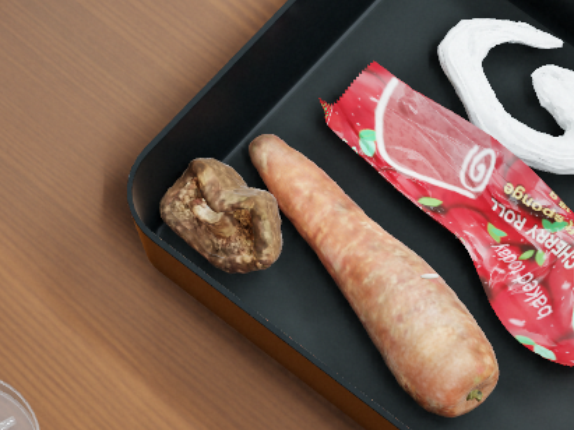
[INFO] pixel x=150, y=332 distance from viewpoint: 1.05 m.
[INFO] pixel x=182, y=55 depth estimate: 1.10 m.
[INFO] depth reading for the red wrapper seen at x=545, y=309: 1.04 m.
